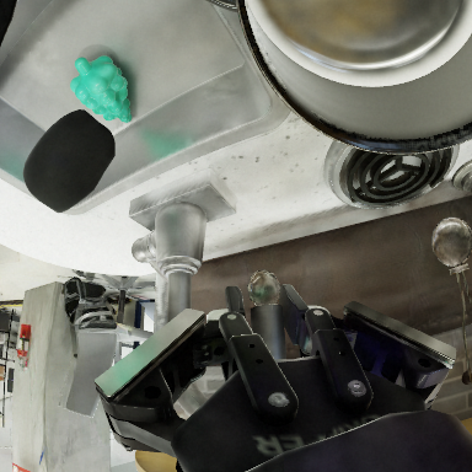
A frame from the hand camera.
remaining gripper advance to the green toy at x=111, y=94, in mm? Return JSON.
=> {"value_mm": 51}
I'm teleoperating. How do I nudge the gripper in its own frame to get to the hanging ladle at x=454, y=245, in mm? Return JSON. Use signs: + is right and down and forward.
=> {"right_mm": 191, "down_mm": -30, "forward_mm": 20}
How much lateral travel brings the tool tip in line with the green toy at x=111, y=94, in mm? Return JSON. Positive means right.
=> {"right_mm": -105}
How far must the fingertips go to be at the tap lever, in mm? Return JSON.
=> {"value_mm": 133}
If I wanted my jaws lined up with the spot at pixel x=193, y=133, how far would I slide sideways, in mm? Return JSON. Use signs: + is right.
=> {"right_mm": -42}
